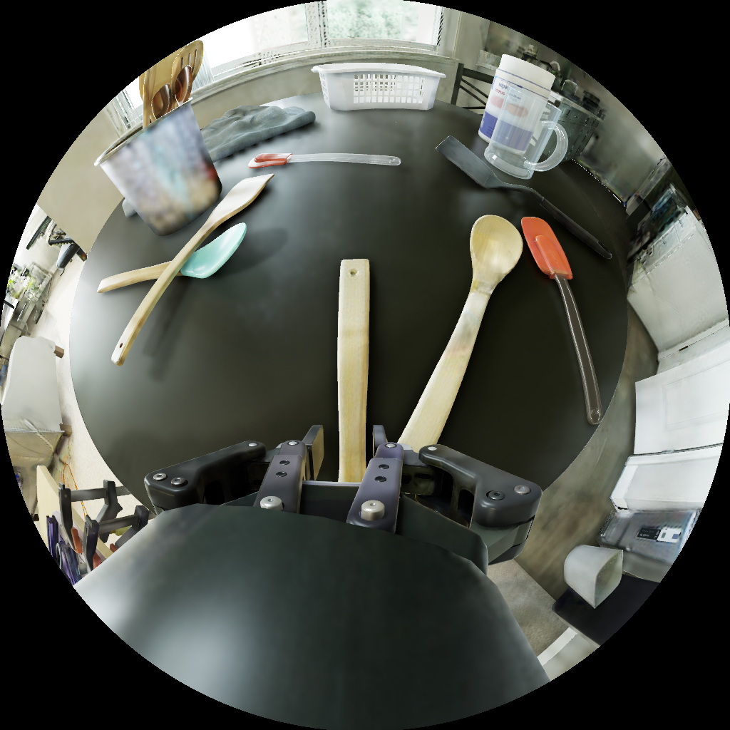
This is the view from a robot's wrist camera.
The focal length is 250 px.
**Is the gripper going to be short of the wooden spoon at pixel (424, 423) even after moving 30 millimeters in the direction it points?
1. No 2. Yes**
1. No

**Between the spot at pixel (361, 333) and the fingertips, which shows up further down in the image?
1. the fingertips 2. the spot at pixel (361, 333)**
1. the fingertips

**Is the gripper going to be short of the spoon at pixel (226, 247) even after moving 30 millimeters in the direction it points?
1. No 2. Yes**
2. Yes

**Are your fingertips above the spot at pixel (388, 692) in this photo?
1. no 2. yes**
2. yes

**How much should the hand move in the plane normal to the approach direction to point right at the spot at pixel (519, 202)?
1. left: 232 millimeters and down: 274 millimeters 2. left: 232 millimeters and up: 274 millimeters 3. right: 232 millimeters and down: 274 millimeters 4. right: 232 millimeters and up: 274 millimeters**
4. right: 232 millimeters and up: 274 millimeters

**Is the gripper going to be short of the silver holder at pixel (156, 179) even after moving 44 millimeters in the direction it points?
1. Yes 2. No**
2. No

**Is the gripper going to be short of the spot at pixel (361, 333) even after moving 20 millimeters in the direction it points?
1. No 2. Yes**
2. Yes

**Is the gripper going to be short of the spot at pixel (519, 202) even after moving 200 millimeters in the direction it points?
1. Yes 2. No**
2. No

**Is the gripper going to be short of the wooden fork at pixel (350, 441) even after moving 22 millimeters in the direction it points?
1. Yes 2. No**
2. No

